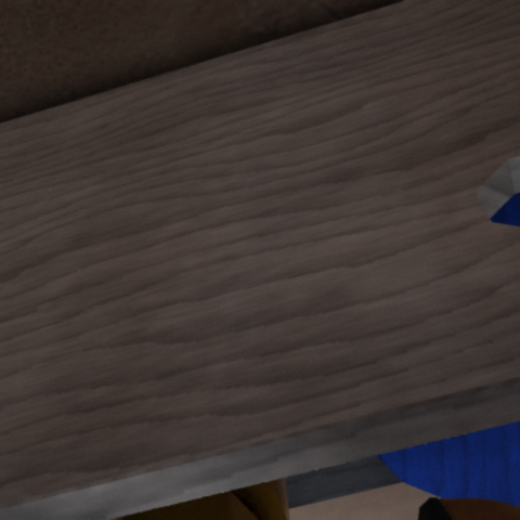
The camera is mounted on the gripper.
Along the approach direction, how far is pixel (413, 332) past the fingertips? 10 millimeters
Does pixel (413, 332) lie left or right of the jaws? Right
